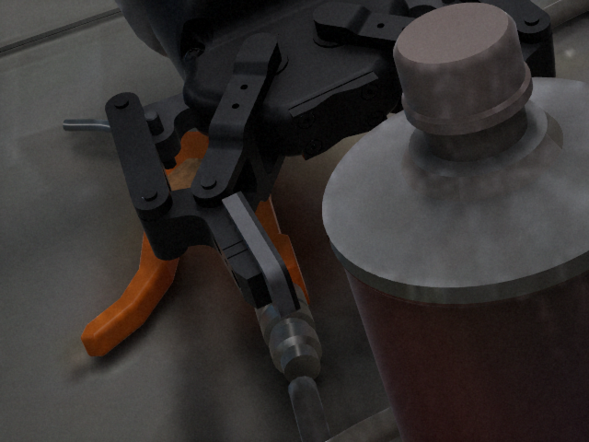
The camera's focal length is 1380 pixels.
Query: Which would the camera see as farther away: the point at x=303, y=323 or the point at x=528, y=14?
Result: Between the point at x=303, y=323 and the point at x=528, y=14, the greater distance from the camera belongs to the point at x=303, y=323.
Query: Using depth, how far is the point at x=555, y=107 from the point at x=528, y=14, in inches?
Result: The 3D distance between the point at x=555, y=107 and the point at x=528, y=14 comes to 4.4 inches.
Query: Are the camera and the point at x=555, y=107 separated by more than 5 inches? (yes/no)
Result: Yes
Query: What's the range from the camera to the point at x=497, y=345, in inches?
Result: The distance between the lens and the point at x=497, y=345 is 12.6 inches.
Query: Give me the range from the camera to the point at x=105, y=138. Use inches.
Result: Relative to the camera, the point at x=105, y=138 sits at a depth of 28.0 inches.
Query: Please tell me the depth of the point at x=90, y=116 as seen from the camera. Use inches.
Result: The point at x=90, y=116 sits 28.9 inches from the camera.
